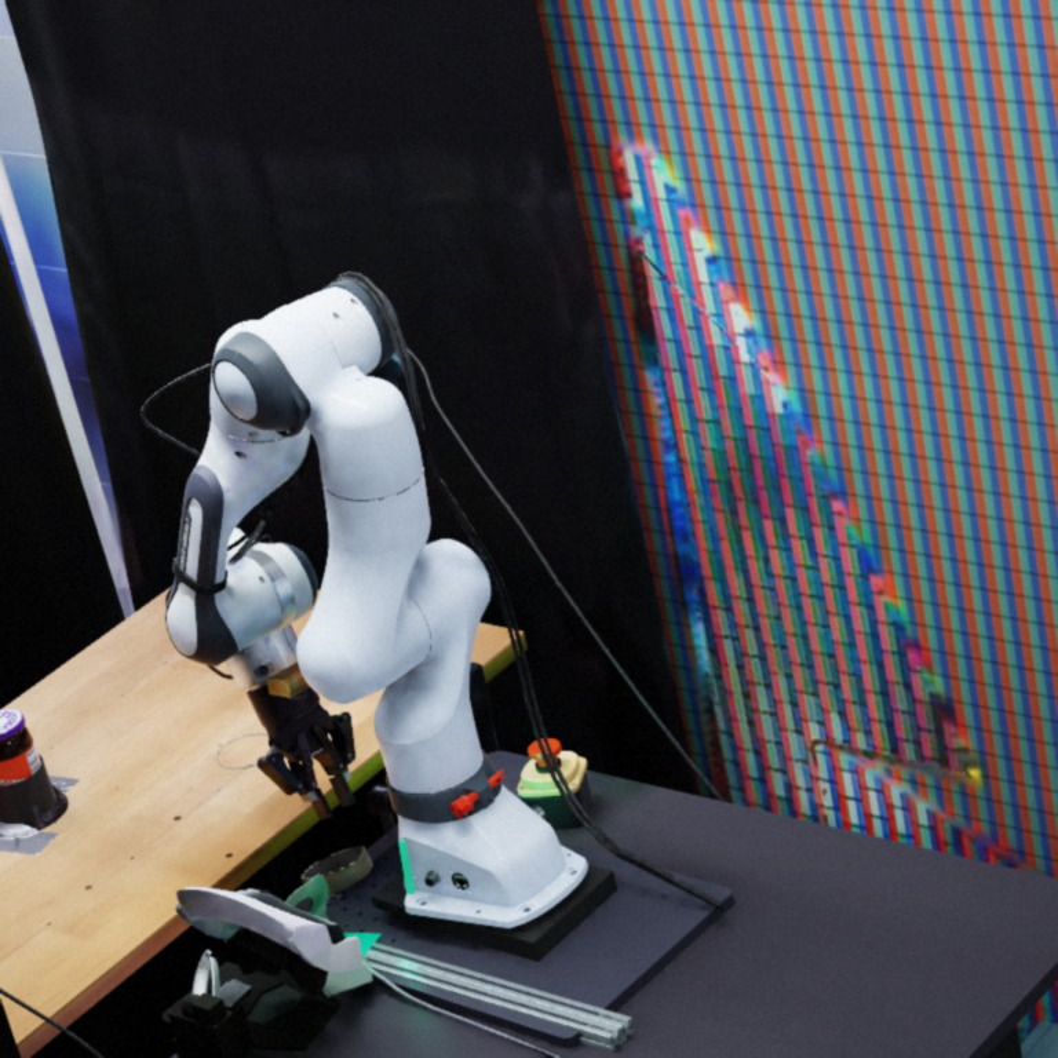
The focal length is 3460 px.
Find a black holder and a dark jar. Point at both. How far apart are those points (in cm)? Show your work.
Black holder: pixel (30, 812), depth: about 432.3 cm
Dark jar: pixel (14, 756), depth: about 429.4 cm
Offset in the image plane: about 7.3 cm
Depth offset = 432.3 - 429.4 = 2.9 cm
Total distance = sqrt(offset in the image plane^2 + depth offset^2) = sqrt(7.3^2 + 2.9^2) = 7.9 cm
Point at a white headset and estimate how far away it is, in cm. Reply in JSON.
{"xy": [314, 971], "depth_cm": 378.6}
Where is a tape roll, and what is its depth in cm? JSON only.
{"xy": [347, 869], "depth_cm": 404.6}
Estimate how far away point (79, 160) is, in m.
4.830
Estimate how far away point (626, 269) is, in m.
4.469
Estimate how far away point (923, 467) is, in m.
4.307
